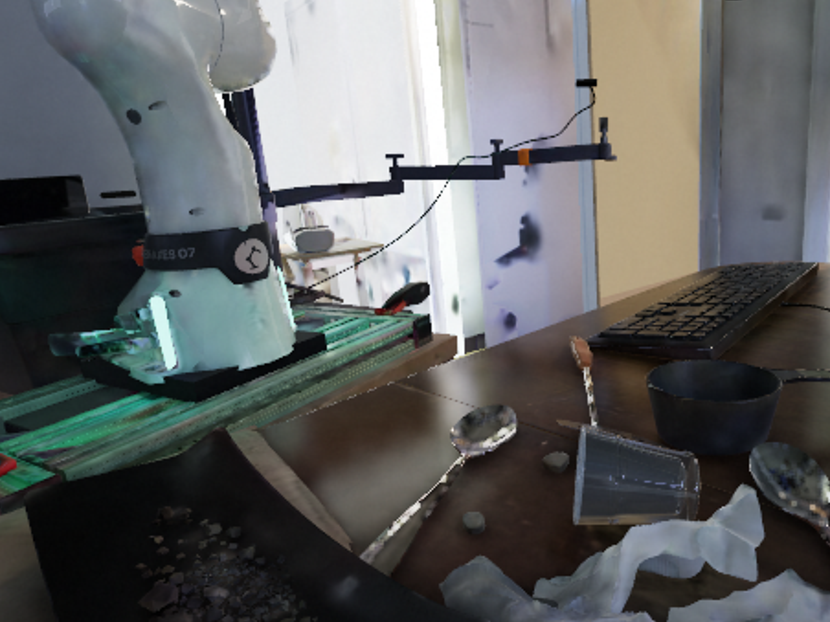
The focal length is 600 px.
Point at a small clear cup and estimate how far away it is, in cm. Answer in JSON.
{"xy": [612, 463], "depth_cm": 31.0}
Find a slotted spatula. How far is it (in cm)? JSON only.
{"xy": [579, 344], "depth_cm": 61.2}
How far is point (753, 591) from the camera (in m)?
0.247
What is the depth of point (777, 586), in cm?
24.4
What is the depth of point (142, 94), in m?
0.523
